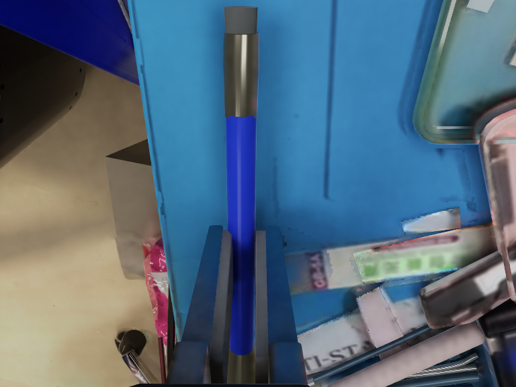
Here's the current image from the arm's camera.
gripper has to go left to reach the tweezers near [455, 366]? No
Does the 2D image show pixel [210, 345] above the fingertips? No.
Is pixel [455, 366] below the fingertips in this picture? Yes.
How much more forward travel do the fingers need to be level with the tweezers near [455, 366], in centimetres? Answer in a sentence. Ignoring sideways offset, the tweezers near [455, 366] is ahead of the fingertips along the gripper's pointing direction by 1.4 cm.
